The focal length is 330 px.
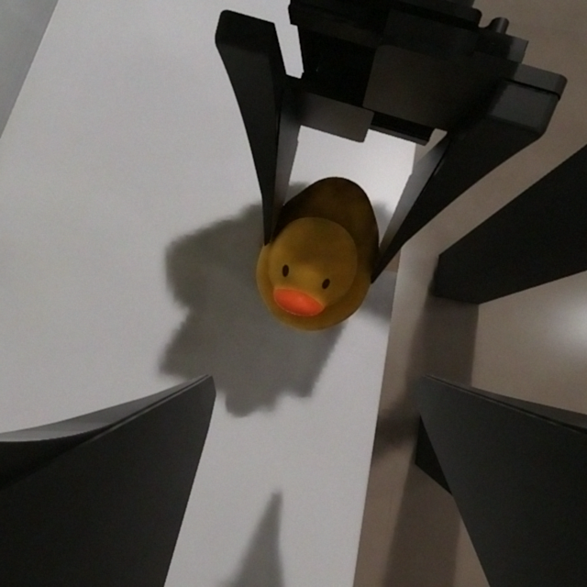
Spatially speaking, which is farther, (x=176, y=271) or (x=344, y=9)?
(x=176, y=271)

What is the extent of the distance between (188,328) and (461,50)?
9.96 inches

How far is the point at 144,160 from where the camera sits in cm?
31.8

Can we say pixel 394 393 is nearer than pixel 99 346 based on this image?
No

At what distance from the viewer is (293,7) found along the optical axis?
0.11 m

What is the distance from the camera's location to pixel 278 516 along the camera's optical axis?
256 millimetres

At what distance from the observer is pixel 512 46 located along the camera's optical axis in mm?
109

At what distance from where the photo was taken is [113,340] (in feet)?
0.93

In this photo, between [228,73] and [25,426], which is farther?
[25,426]

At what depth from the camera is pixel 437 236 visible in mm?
1102

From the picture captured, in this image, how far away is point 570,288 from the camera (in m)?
1.06

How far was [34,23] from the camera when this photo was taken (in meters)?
0.35

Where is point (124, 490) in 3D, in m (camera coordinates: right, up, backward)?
(-0.031, -0.036, -0.062)

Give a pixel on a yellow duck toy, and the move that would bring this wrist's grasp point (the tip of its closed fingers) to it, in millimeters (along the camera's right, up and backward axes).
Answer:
(301,254), offset (-5, 51, -33)

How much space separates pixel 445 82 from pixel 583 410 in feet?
4.14

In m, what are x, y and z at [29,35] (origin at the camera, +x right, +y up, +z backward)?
(-0.272, 0.266, -0.345)

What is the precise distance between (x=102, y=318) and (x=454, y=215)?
112.3cm

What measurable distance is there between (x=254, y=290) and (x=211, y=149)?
14.4 centimetres
